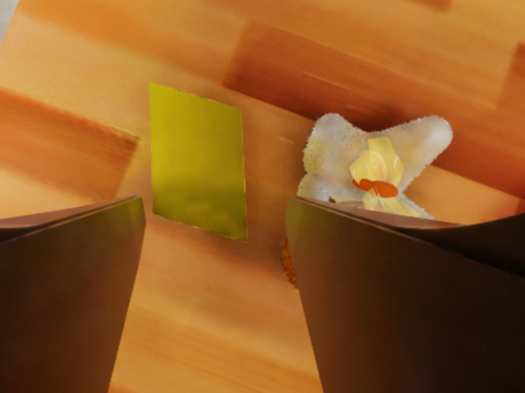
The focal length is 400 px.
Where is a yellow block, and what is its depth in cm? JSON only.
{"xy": [213, 136], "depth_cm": 11.8}
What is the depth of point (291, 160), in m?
0.158
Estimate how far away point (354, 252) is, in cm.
6.5
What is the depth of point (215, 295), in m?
0.154
